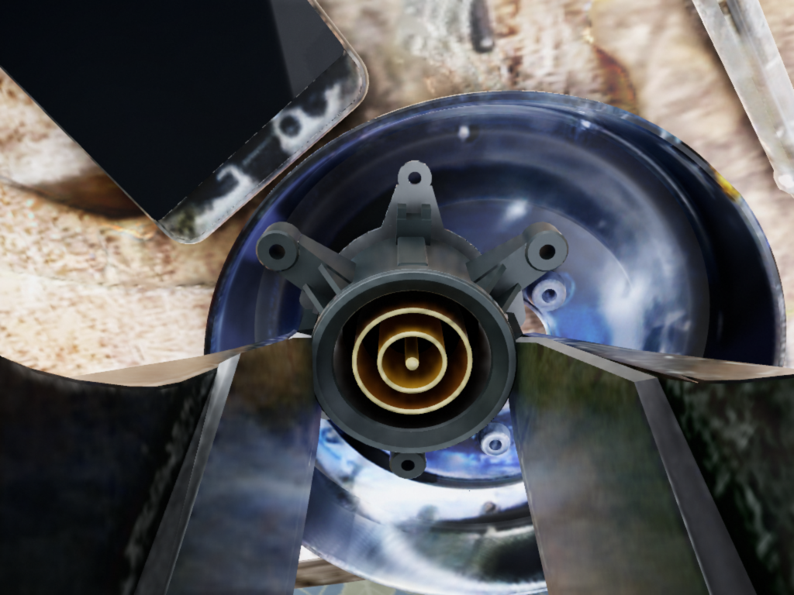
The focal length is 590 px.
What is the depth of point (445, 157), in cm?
16.0
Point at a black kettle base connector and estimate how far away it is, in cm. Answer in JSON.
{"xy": [429, 348], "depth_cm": 11.8}
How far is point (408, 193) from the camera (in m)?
0.115
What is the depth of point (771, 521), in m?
0.038
